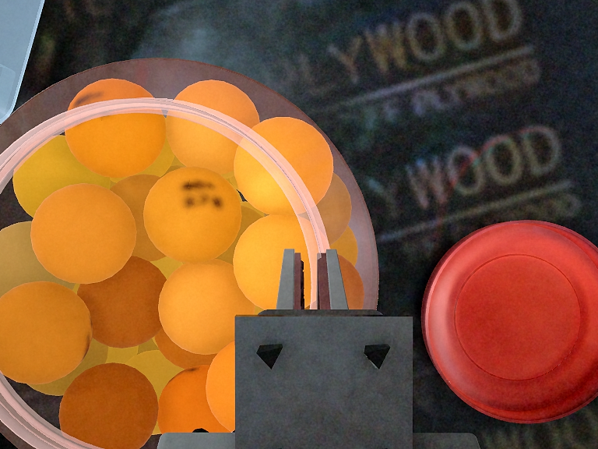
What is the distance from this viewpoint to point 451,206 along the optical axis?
0.43 meters

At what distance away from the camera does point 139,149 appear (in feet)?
0.83

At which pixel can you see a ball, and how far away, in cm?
(36, 347), 23.7 cm

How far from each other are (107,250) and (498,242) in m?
0.27

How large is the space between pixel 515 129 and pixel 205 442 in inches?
14.03

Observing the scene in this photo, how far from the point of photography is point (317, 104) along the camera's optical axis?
0.43m

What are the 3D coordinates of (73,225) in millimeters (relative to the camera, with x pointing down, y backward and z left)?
(0, -239, 83)

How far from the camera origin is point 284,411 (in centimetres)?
9.9

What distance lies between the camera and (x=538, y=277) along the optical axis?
421mm

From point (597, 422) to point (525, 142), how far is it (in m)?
0.19

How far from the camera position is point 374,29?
0.43 m

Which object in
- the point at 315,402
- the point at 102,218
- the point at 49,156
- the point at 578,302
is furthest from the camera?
the point at 578,302

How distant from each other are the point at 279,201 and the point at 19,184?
0.363 ft

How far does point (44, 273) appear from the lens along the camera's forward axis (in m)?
0.27

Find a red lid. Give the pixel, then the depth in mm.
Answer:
(484, 342), 421 mm

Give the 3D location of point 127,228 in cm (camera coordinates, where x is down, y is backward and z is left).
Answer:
(0.2, -25.2, 6.7)

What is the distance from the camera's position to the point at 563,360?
42.1cm

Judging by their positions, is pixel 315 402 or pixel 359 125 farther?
pixel 359 125

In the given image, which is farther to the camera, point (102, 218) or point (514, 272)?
point (514, 272)
